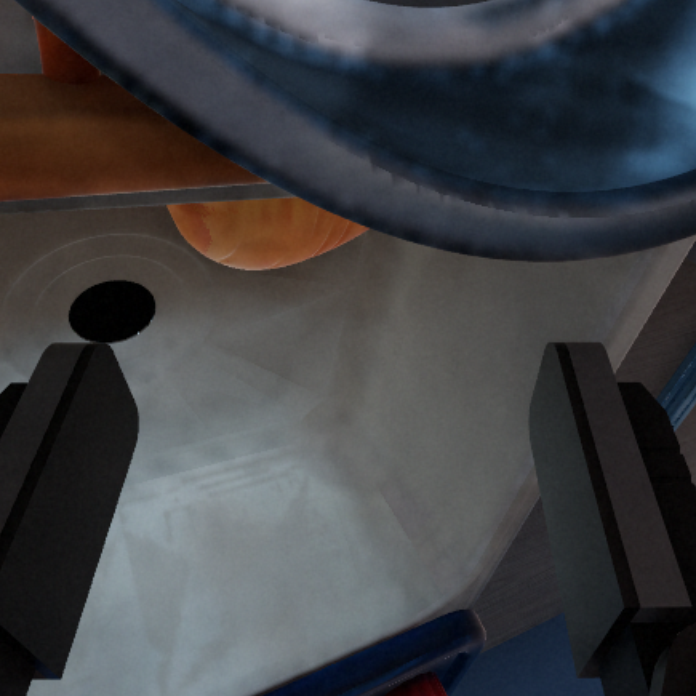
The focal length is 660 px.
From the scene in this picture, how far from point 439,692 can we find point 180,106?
0.680ft

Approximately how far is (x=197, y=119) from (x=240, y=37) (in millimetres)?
28

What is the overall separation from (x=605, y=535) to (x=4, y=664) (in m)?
0.065

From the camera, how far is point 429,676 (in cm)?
20.0

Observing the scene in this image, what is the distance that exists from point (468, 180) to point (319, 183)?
0.036ft

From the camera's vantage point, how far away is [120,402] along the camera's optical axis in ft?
0.325

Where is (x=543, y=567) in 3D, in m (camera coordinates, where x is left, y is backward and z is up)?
(-0.179, -0.606, -0.199)

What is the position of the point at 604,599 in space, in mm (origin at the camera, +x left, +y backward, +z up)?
(-27, -70, -26)

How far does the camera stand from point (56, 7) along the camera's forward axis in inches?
0.82

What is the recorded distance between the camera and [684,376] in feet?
1.434

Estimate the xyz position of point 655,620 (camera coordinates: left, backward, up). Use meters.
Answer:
(-0.031, -0.067, -0.027)

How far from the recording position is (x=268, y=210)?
10.8cm

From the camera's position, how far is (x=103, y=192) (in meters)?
0.050

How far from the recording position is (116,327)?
0.508ft

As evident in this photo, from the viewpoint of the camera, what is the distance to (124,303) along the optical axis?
15.1cm

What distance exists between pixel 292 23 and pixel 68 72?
1.8 centimetres

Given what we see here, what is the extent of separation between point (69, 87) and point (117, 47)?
0.096ft

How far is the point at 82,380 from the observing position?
0.284ft
